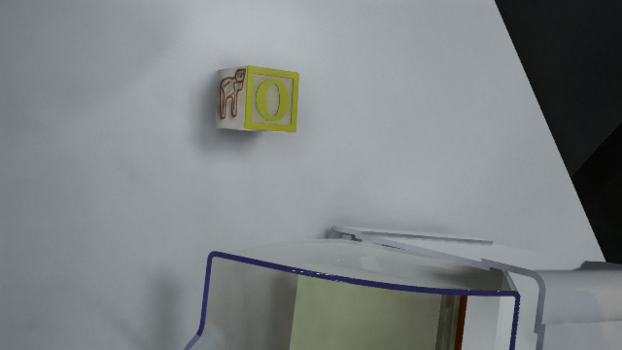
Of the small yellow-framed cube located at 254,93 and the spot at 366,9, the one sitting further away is the spot at 366,9.
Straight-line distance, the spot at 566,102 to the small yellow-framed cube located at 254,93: 78.6 cm.
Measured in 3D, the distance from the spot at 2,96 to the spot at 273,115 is 11.5 cm.
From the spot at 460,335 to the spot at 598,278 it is 7.3 cm.
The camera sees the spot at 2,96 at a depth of 23.4 cm.
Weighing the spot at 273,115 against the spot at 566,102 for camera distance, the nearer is the spot at 273,115.
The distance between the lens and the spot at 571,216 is 50.9 cm.
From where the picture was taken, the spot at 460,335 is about 29.7 cm away.
